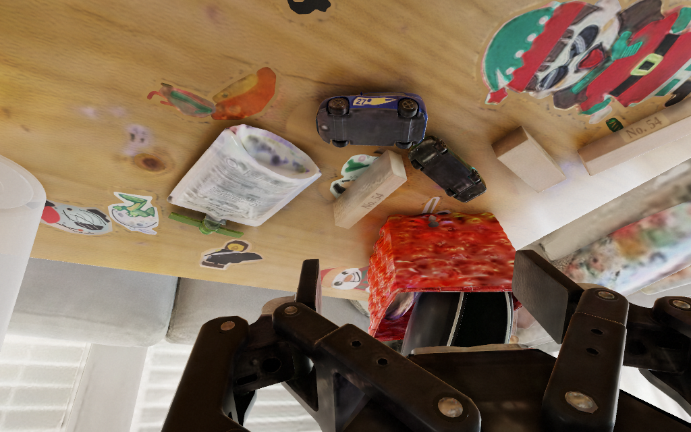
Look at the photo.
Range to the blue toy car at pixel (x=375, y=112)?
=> around 21.1 cm
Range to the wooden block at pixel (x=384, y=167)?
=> around 26.8 cm
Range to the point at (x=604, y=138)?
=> around 28.2 cm
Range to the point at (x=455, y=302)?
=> around 30.9 cm
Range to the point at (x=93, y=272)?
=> around 101.9 cm
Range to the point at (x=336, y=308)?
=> around 153.0 cm
